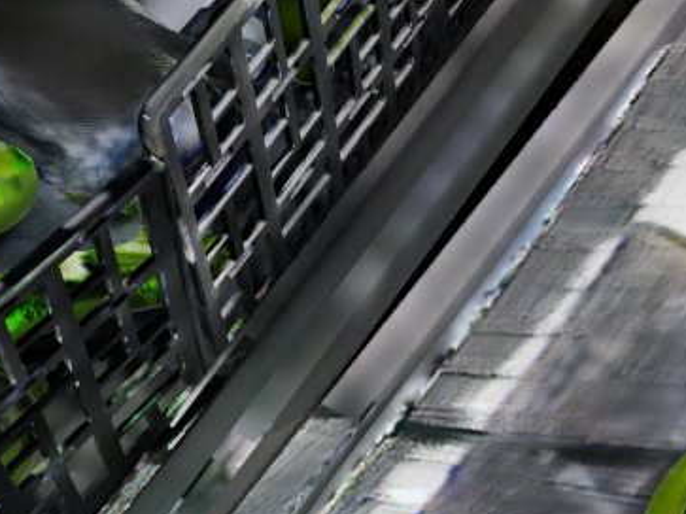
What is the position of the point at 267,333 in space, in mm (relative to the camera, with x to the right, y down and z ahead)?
(-29, 30, 681)

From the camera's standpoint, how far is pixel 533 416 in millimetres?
707

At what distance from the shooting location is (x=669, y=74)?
815mm

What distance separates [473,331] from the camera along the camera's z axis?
0.73 m

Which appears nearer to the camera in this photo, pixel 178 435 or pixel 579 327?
pixel 178 435

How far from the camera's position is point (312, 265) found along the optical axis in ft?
2.27

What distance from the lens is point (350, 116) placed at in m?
0.70

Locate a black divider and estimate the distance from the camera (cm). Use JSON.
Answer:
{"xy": [318, 171], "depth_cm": 75.3}

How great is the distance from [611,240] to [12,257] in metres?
0.26

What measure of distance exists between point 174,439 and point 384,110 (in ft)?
0.56

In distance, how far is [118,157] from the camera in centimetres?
68.2

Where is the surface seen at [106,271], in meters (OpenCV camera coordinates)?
(-0.077, 0.005, 0.567)

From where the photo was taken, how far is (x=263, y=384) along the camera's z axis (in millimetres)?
702

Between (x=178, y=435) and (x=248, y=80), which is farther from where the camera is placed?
(x=178, y=435)

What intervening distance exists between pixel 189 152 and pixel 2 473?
155 mm

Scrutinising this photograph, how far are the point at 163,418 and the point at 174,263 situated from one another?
9.3 centimetres

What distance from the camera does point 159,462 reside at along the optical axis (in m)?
0.65

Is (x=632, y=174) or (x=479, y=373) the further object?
(x=632, y=174)
